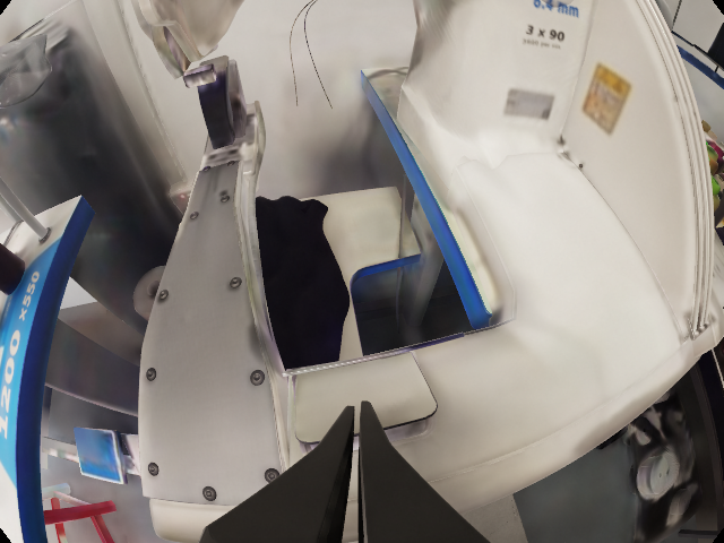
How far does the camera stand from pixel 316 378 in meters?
0.163

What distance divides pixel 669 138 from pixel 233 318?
13.95 inches

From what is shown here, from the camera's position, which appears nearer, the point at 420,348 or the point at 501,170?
the point at 420,348

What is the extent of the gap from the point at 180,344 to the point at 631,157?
0.386 metres

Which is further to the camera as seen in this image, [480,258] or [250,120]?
[250,120]

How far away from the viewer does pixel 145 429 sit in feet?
0.429

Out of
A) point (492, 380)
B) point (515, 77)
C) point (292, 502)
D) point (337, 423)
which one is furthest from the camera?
point (515, 77)

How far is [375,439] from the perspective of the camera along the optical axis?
0.071 m

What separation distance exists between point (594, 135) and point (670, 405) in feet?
4.786

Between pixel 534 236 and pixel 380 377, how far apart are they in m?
0.163

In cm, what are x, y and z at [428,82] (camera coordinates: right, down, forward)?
(7.5, -21.6, 29.6)

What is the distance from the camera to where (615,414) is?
140 mm

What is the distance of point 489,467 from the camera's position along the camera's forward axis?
0.432ft

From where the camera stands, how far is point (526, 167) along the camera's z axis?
253 mm

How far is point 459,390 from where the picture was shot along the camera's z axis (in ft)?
0.511

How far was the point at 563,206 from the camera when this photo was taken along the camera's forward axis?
0.227 metres

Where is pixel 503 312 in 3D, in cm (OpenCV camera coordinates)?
(10.7, 3.1, 21.1)
